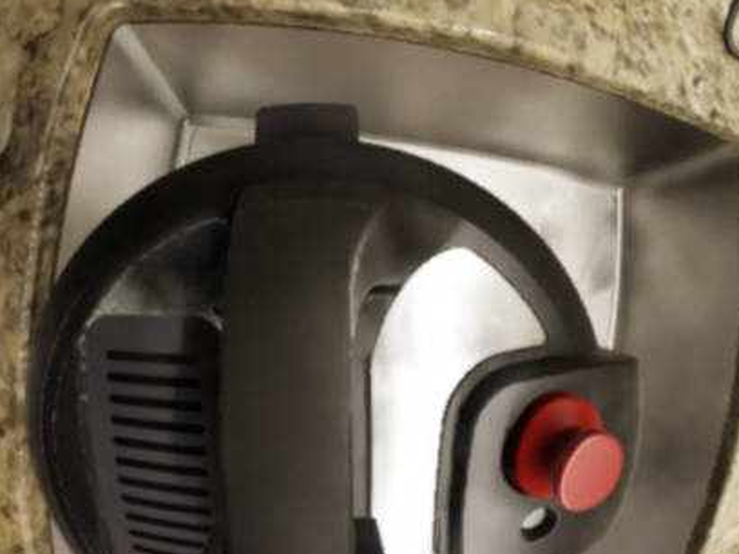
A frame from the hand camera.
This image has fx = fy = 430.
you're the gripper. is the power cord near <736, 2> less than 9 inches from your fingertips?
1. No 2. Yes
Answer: 1
